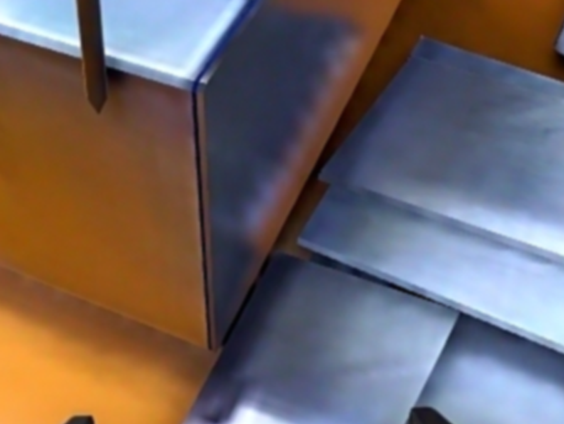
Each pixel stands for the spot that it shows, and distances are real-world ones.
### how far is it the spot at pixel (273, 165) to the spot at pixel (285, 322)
3.3 cm.

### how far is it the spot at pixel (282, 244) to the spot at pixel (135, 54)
8.7 cm.

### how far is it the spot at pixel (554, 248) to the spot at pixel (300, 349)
5.8 cm.

